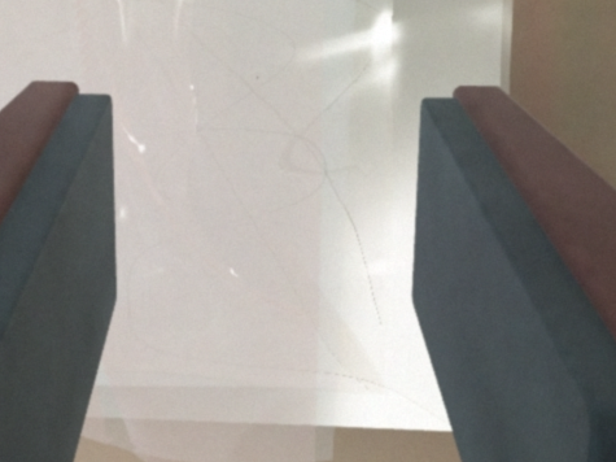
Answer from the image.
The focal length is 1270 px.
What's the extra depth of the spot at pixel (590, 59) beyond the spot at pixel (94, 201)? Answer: I'd say 7.7 cm.
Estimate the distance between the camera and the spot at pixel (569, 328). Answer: Around 6.4 cm.
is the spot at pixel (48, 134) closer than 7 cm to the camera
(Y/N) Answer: N
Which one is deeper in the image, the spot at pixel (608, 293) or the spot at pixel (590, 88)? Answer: The spot at pixel (590, 88) lies farther out.
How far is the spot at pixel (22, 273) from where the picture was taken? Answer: The depth is 6.9 cm.
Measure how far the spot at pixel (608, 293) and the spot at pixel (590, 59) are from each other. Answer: Straight line: 11.4 cm.
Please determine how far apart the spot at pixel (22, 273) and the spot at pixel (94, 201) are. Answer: Best guess: 2.9 cm.
